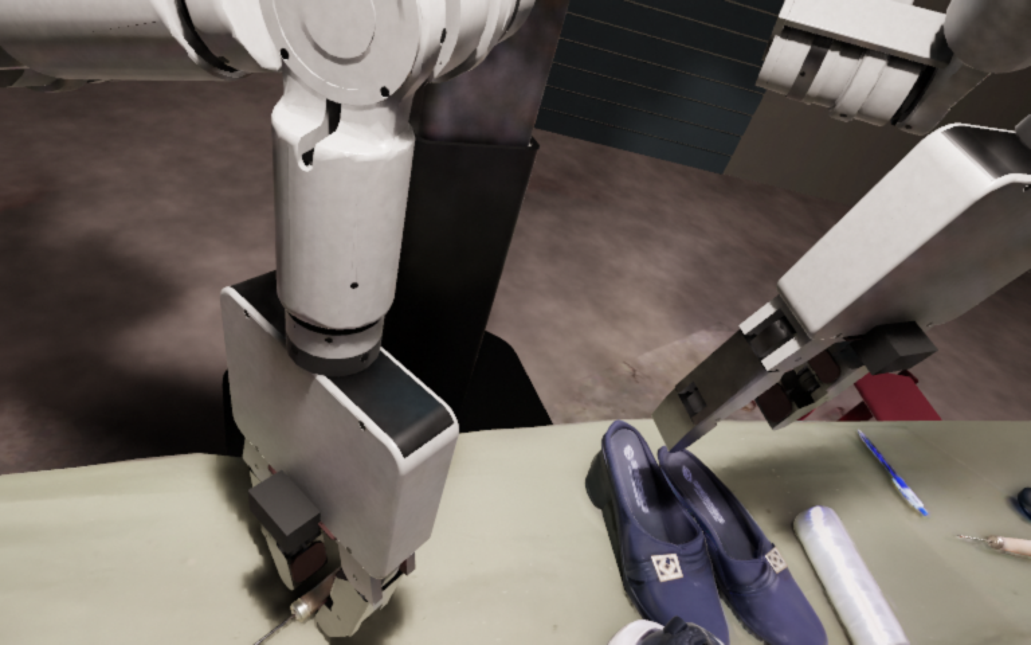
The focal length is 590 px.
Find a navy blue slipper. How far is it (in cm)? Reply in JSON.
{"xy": [665, 535], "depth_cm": 59.6}
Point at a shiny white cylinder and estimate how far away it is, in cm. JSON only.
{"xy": [822, 554], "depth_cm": 64.5}
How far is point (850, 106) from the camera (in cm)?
50.0
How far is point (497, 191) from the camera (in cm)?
64.3
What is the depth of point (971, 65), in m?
0.406
